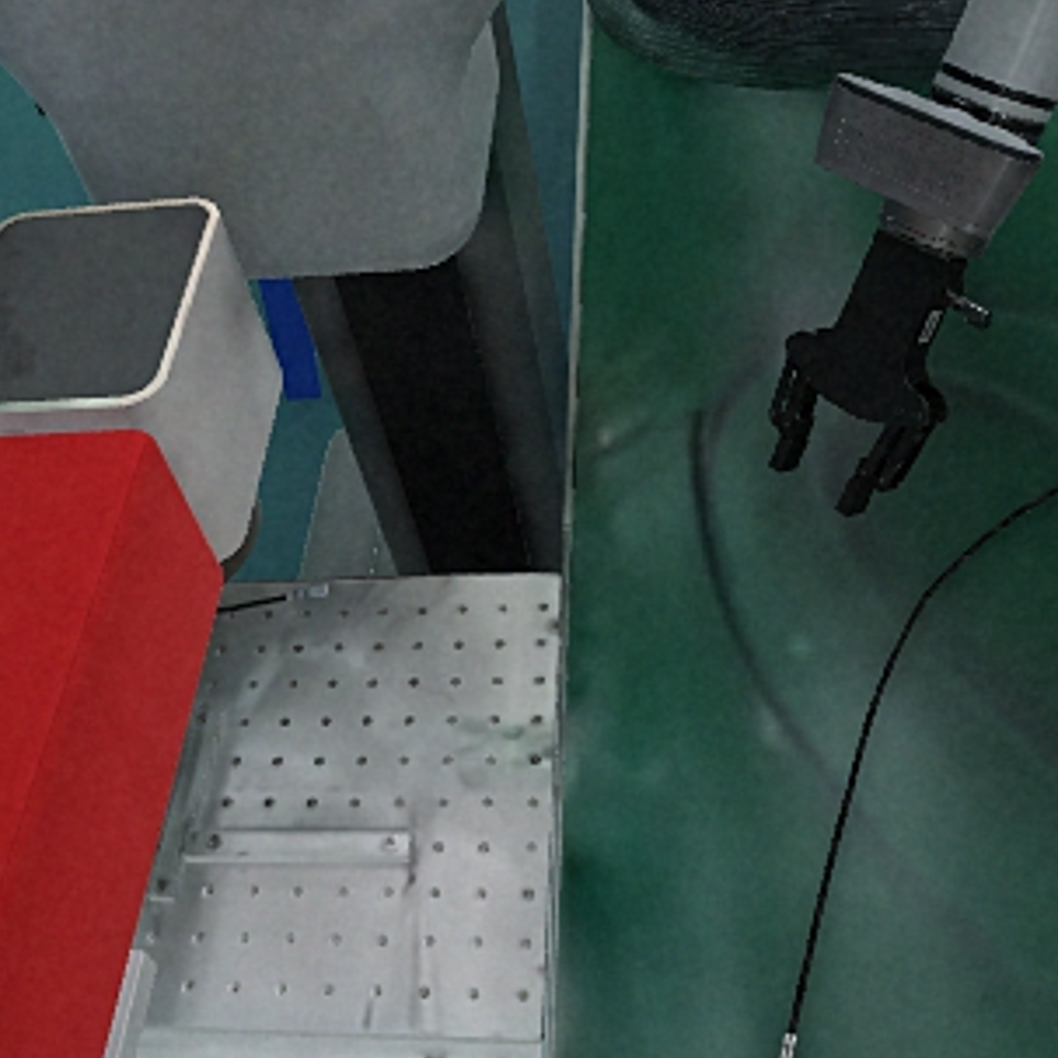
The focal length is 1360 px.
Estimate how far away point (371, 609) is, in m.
0.855
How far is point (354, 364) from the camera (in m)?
1.035
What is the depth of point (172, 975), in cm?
71.5
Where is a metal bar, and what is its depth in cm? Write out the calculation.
Pixel: (291, 850)
Opposite edges: (185, 846), (411, 846)
Span in the image = 411 - 185 = 226 px
True span ≈ 12.8 cm
Depth = focal length · true span / span in the image = 1360 · 12.8 / 226 = 77.0 cm
